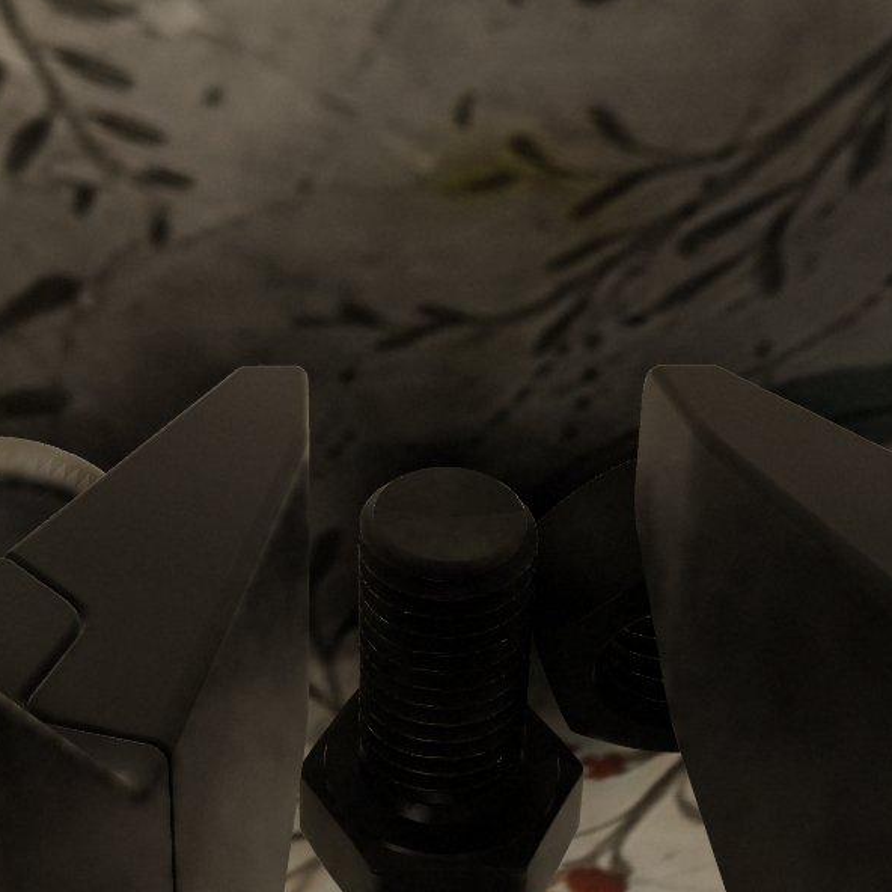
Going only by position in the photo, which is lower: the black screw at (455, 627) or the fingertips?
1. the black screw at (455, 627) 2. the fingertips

1. the black screw at (455, 627)

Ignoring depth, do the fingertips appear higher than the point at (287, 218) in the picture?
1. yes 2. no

2. no

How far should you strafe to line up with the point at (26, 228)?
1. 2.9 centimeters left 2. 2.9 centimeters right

1. 2.9 centimeters left

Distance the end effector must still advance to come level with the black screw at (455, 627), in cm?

0.9 centimeters

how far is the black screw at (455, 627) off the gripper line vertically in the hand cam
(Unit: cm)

1.8 centimeters down

